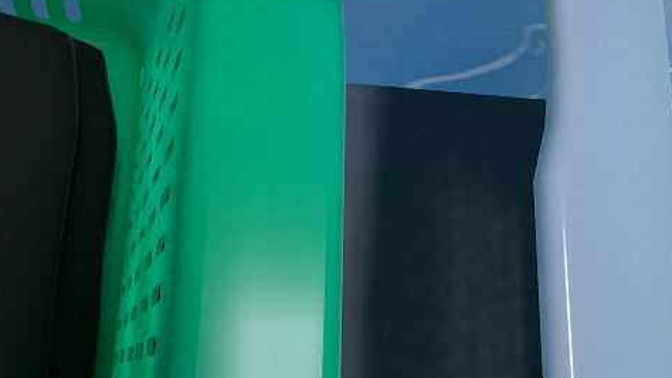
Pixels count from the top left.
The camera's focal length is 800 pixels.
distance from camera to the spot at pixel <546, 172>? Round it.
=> 4 inches.
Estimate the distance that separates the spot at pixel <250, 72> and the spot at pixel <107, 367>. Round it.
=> 4 inches.
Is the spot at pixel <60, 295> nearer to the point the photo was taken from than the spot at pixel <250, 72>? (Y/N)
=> N.
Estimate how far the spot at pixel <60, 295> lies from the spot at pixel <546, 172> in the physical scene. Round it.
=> 4 inches.
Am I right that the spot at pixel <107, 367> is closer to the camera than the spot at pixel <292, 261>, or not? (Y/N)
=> N.
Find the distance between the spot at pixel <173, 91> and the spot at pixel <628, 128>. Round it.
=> 3 inches.
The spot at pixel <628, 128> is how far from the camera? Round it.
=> 4 inches.
